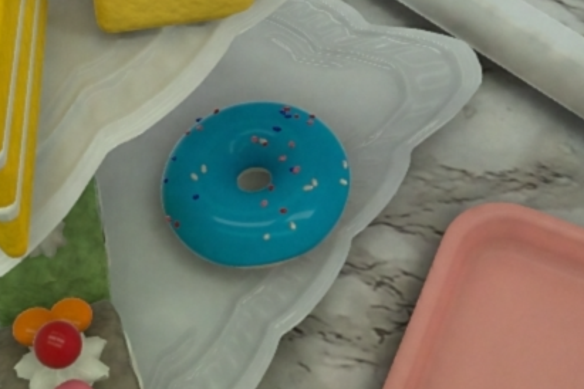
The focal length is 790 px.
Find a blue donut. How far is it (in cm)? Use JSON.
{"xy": [257, 219], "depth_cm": 25.9}
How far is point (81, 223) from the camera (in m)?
0.242
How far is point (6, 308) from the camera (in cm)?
23.9
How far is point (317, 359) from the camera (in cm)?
26.9
